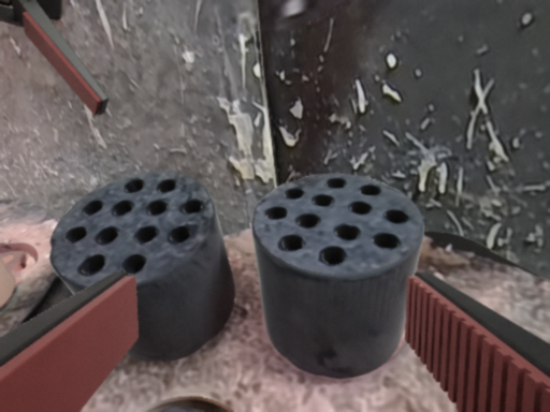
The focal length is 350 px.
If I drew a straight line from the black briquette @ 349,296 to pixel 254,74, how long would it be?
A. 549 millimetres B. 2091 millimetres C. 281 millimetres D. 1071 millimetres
C.
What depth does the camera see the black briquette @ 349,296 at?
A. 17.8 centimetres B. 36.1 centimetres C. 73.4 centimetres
A.
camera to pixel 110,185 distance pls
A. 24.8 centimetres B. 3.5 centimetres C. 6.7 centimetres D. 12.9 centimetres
A.
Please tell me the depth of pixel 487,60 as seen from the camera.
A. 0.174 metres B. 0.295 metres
B.
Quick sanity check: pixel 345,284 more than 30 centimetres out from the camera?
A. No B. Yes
A.
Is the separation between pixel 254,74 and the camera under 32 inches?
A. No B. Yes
B.
